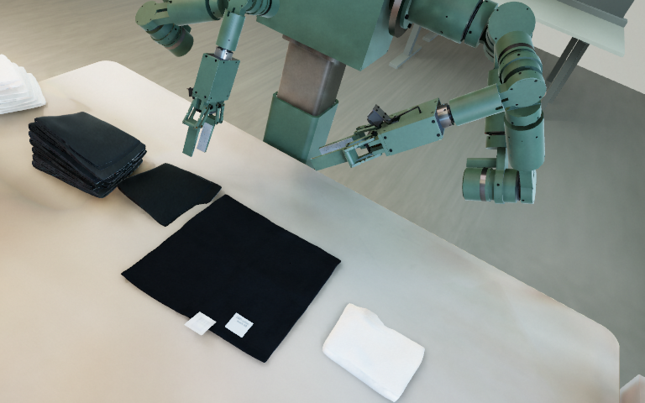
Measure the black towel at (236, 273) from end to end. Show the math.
Actual size ≈ 31.2 cm
Edge pixels: (177, 230), (298, 318)
Apparent size = √((298 − 177)² + (318 − 230)²) = 150 px
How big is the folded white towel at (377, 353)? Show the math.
Actual size ≈ 16.5 cm
Edge pixels: (335, 324), (411, 377)
Apparent size = √((411 − 335)² + (377 − 324)²) = 93 px
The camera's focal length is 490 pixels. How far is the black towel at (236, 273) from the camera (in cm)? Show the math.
Distance from the camera = focal length × actual size ÷ apparent size = 490 × 31.2 ÷ 150 = 101.9 cm
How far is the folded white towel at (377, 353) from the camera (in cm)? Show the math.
Distance from the camera = focal length × actual size ÷ apparent size = 490 × 16.5 ÷ 93 = 86.9 cm
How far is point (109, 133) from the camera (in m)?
1.067
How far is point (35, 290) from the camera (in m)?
0.833
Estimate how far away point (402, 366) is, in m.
0.891
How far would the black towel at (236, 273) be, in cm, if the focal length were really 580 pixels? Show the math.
Distance from the camera = focal length × actual size ÷ apparent size = 580 × 31.2 ÷ 150 = 120.6 cm
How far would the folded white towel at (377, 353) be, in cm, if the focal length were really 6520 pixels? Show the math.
Distance from the camera = focal length × actual size ÷ apparent size = 6520 × 16.5 ÷ 93 = 1156.8 cm
